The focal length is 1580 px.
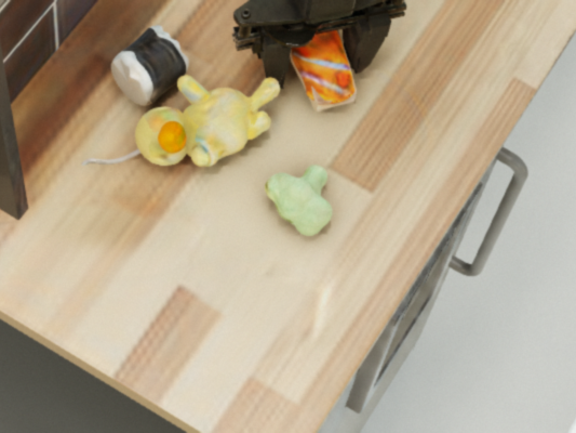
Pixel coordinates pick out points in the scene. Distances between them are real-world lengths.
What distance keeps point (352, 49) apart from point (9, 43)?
0.632 feet

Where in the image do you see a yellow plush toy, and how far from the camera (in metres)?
(226, 112), 0.869 metres

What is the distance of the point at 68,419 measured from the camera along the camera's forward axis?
3.617 feet

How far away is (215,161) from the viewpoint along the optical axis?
0.87 m

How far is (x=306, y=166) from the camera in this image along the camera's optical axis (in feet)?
2.94

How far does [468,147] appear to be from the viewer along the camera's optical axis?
0.91 meters

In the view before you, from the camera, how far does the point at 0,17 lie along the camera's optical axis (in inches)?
32.19

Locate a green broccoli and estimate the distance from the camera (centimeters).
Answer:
(305,202), 85.6 centimeters

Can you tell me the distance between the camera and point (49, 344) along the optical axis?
33.02 inches

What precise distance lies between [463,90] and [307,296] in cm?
16.4

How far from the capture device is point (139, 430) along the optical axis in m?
1.03

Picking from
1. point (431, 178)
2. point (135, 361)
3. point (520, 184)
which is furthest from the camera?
point (520, 184)

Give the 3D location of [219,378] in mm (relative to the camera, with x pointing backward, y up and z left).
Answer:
(-832, -85, 36)

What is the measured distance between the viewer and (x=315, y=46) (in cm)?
90.0

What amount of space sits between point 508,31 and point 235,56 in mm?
166

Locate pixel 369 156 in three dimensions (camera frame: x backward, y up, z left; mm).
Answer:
(-902, 34, -46)

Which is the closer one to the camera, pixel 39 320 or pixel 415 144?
pixel 39 320

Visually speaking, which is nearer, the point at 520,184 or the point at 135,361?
the point at 135,361

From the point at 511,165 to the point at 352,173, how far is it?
9.92 inches
